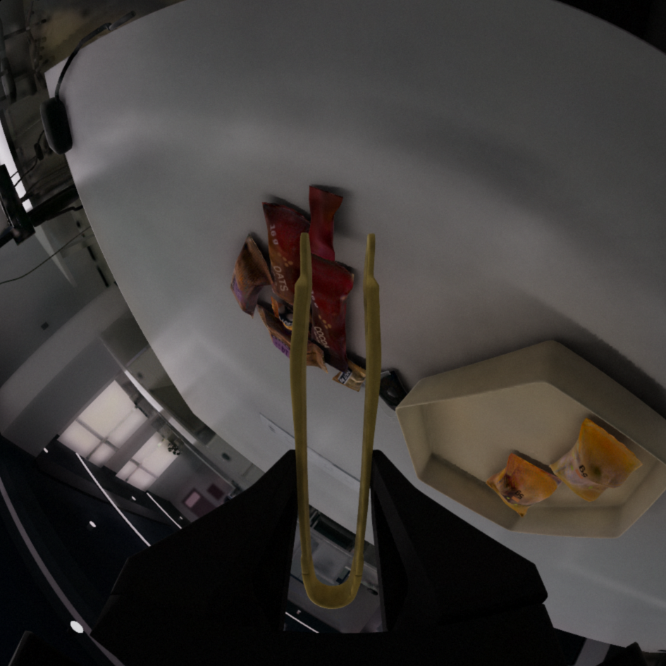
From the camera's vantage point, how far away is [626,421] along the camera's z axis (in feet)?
0.386

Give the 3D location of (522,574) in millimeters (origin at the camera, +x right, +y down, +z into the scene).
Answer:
(30, 38, 36)

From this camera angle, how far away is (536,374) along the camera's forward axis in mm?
138

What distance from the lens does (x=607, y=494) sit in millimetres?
180

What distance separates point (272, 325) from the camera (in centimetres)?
29.3

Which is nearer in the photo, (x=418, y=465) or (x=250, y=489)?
(x=250, y=489)

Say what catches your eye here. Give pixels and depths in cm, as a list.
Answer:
- yellow wrapped candy (590, 463): 14.9 cm
- small red wrapped sweet (321, 209): 18.1 cm

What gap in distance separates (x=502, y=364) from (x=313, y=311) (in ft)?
0.463

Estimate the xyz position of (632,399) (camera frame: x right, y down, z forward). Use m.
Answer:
(0.167, 0.036, 0.127)

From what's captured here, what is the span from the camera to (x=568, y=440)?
179mm

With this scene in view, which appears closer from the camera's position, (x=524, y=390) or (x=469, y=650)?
(x=469, y=650)

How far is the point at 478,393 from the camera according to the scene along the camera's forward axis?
0.164 meters

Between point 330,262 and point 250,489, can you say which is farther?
point 330,262

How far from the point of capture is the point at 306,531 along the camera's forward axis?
0.347 ft

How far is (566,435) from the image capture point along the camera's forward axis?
177 mm

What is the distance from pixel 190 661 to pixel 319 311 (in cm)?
22.1

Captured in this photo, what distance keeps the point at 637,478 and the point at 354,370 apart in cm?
25.2

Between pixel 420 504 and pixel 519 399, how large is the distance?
0.157 meters
